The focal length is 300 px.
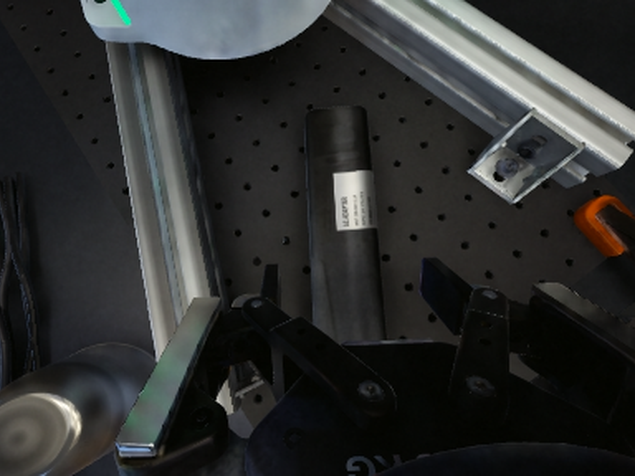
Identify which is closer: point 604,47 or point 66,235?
point 66,235

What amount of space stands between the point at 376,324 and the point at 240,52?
0.178 m

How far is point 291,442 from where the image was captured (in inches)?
2.63

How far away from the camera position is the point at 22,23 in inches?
9.24

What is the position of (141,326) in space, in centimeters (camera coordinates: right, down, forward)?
(-13.1, 6.5, 21.2)

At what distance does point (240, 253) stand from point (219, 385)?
0.116 m

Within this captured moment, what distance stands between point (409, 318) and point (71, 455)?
209 mm

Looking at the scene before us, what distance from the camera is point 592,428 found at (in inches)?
2.88

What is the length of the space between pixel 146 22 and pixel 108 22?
27 millimetres

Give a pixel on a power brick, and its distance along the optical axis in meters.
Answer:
[339,131], 0.205 meters

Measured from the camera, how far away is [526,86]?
0.675 ft

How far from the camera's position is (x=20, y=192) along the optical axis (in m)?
0.216

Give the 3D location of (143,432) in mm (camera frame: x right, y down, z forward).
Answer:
(-37, 41, 61)

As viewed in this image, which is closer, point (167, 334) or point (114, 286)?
point (167, 334)

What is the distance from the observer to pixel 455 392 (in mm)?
74

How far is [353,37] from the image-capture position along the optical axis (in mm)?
250

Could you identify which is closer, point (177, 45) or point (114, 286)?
point (177, 45)

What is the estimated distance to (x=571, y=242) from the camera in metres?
0.230
